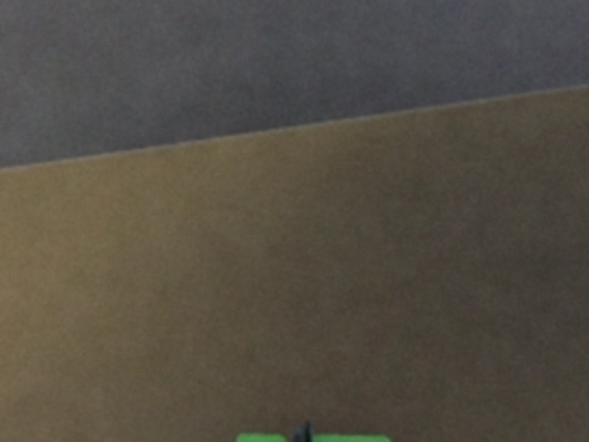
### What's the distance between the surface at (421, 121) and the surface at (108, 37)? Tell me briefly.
Looks like 0.084 m.

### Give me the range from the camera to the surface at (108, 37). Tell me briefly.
Its depth is about 0.307 m.

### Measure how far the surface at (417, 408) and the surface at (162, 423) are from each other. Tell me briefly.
Around 0.029 m, point to point.

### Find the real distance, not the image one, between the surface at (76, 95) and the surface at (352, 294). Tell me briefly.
0.113 m

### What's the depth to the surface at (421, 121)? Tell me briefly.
The camera is 0.241 m from the surface at (421, 121).

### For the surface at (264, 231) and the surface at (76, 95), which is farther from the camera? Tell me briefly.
The surface at (76, 95) is the more distant one.

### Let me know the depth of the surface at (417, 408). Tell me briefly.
Looks like 0.196 m.

